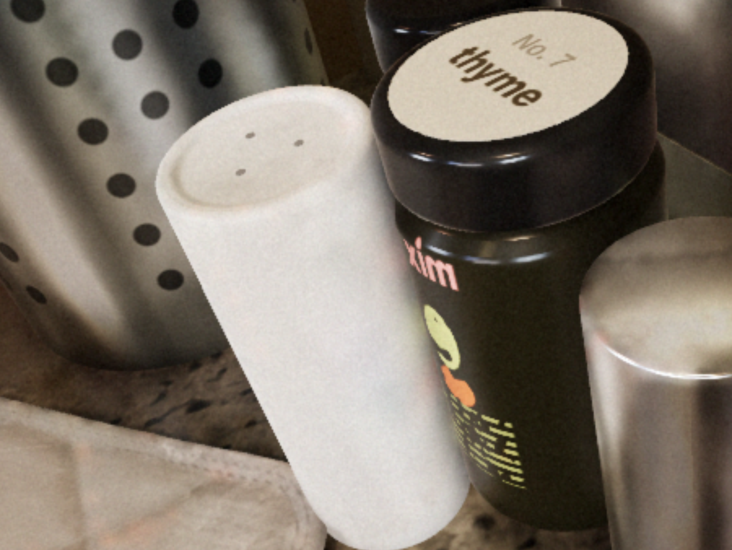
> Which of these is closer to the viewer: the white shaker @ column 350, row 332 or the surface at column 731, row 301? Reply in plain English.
The surface at column 731, row 301 is closer to the camera.
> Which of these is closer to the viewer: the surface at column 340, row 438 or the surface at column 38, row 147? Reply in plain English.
The surface at column 340, row 438 is closer to the camera.
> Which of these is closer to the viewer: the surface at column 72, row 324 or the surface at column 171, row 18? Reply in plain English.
The surface at column 171, row 18 is closer to the camera.
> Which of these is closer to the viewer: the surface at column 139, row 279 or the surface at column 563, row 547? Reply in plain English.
The surface at column 563, row 547 is closer to the camera.
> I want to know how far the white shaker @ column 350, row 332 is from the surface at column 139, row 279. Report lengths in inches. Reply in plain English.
About 3.9 inches apart.
